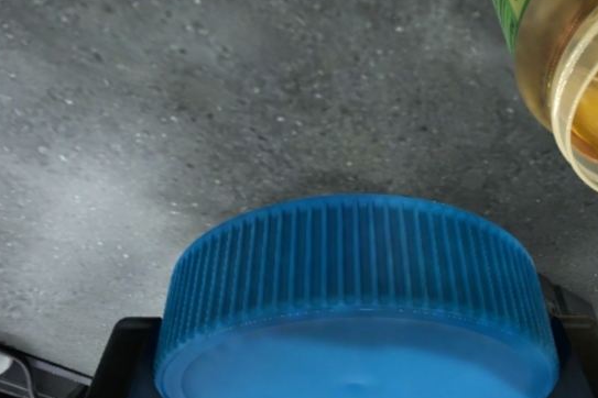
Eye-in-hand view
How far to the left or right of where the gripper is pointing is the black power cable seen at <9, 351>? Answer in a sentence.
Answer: The off-center distance of the black power cable seen at <9, 351> from the gripper centerline is 259 mm to the left.
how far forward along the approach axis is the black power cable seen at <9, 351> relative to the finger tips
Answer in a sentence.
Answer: The forward distance from the fingertips along the gripper's pointing direction to the black power cable seen at <9, 351> is 224 mm.
